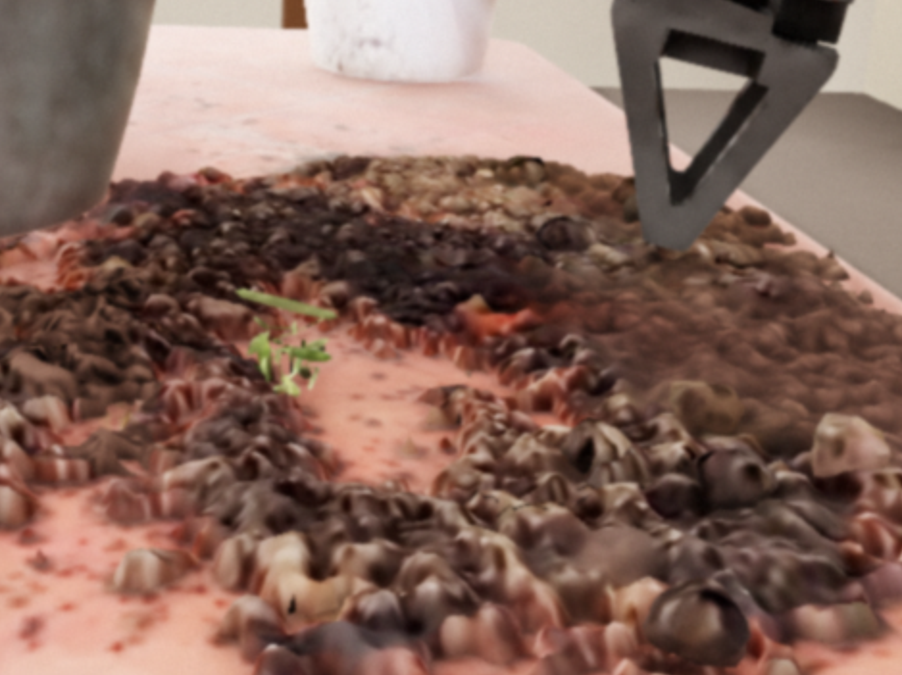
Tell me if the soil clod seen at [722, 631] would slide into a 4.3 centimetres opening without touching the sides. yes
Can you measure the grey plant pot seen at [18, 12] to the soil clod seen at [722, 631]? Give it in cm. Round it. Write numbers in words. thirty-two centimetres
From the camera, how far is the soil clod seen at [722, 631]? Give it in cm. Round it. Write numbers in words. twenty-nine centimetres
